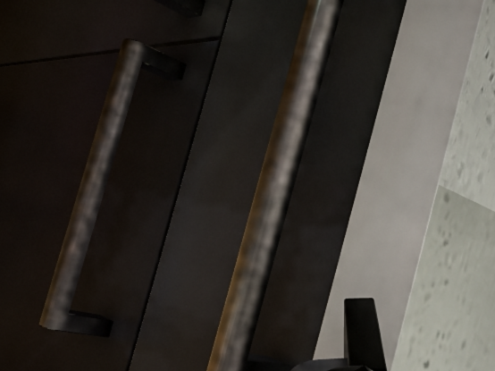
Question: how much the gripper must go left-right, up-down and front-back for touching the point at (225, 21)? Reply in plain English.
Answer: The move that takes the tool tip to the point at (225, 21), in its own frame, is 8.7cm to the left, 7.1cm up and 26.5cm forward.

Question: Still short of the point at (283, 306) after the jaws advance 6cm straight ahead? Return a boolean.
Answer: True

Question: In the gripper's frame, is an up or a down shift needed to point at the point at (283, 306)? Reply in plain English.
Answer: To aim directly at the point at (283, 306), the end effector must shift, in its own frame, down.

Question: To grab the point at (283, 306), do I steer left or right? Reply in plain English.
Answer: Horizontally, the point at (283, 306) is offset from the gripper to the left.

